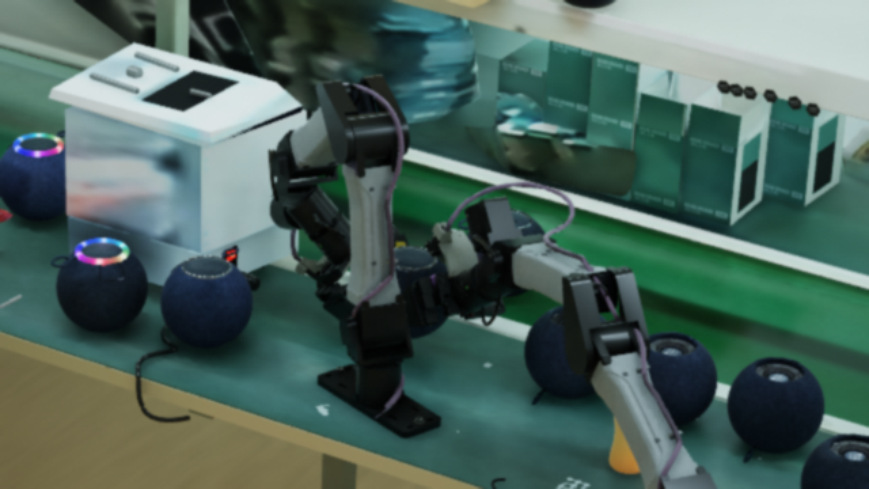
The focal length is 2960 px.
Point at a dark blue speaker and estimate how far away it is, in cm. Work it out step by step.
Pixel: (109, 292)
Edges: (80, 243), (122, 327)
Size in the image = √((122 - 80)² + (327 - 243)²) = 94 px
True size ≈ 13.4 cm
Distance = focal length · true size / size in the image = 2960 · 13.4 / 94 = 422.0 cm
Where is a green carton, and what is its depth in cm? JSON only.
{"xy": [667, 118], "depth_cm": 463.9}
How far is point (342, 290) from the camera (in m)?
4.184
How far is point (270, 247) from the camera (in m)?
4.387
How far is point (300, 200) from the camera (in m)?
4.187
